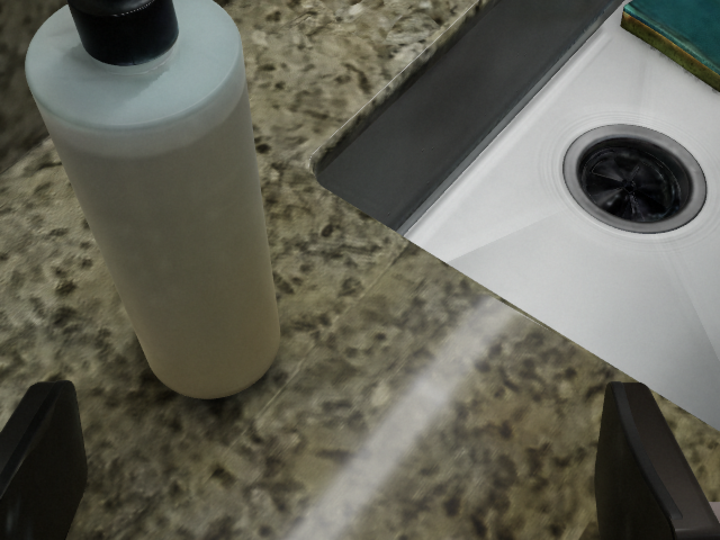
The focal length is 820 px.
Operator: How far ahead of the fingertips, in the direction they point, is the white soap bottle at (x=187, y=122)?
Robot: Roughly 0.092 metres
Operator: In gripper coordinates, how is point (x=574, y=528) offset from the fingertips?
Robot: Right 0.091 metres, down 0.152 metres, forward 0.131 metres
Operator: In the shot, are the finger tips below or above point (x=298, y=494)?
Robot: Above
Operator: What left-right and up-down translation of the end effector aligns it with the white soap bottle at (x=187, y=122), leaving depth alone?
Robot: Left 0.044 metres, up 0.026 metres
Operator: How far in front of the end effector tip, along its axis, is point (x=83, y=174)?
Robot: Roughly 0.102 metres
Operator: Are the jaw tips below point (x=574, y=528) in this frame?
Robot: No
